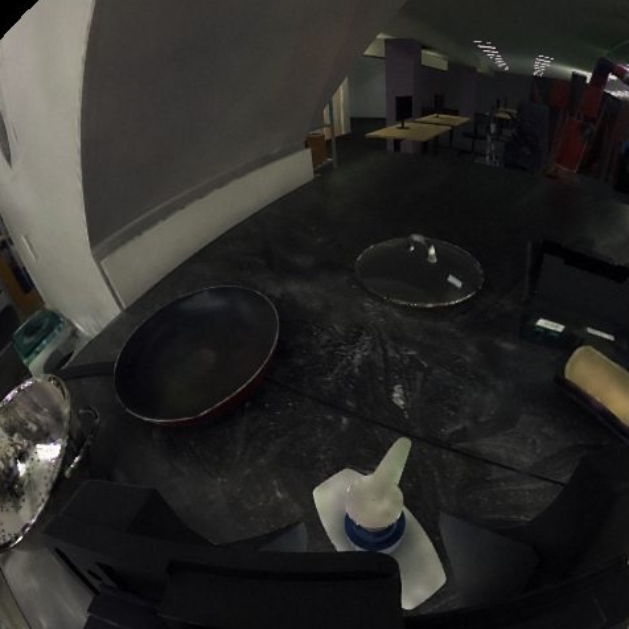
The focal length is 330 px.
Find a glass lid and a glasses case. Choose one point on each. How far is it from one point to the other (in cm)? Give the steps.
Glass lid: at (397, 271), depth ≈ 54.6 cm
Glasses case: at (615, 383), depth ≈ 36.7 cm
Gap in the image plane ≈ 34.4 cm
Depth gap = 54.6 - 36.7 = 17.9 cm
Straight-line distance = √(gap in the image plane² + depth gap²) = √(34.4² + 17.9²) = 38.8 cm
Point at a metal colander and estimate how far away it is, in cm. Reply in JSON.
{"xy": [45, 457], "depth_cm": 31.1}
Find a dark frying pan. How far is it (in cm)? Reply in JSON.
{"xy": [227, 333], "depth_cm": 49.5}
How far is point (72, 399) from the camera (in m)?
0.409
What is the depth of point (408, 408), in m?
0.392
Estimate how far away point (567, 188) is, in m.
1.039
